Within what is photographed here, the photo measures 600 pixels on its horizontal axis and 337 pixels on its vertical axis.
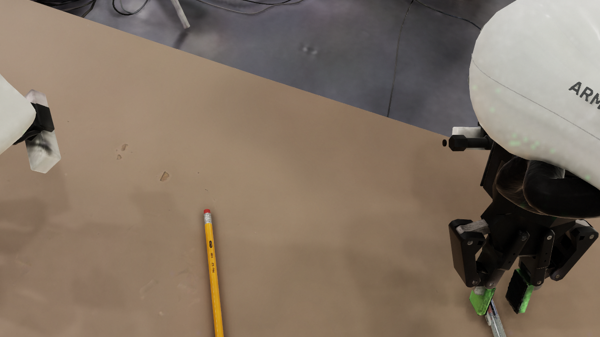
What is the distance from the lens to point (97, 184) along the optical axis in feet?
1.875

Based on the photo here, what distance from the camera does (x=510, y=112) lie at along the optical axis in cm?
29.1

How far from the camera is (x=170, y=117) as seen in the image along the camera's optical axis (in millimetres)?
639

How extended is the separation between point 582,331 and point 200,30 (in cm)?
175.2

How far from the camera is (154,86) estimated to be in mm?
662

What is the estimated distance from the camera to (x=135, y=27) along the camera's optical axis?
1.992 m

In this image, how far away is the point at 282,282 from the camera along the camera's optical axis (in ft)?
1.776

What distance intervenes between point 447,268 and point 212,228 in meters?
0.250

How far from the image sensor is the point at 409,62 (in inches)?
83.23

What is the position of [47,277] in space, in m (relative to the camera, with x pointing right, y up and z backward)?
(-0.233, -0.101, -0.507)

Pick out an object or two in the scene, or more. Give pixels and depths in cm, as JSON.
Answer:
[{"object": "yellow pencil", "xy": [216, 312], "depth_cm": 50.6}]

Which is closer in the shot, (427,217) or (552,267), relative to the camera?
(552,267)

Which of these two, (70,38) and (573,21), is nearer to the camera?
(573,21)

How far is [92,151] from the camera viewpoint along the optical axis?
594 millimetres

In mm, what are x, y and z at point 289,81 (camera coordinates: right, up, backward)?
(-36, 311, -1956)

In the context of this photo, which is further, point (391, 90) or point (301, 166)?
point (391, 90)

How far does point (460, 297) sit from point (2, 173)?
1.593ft

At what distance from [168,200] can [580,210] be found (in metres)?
0.410
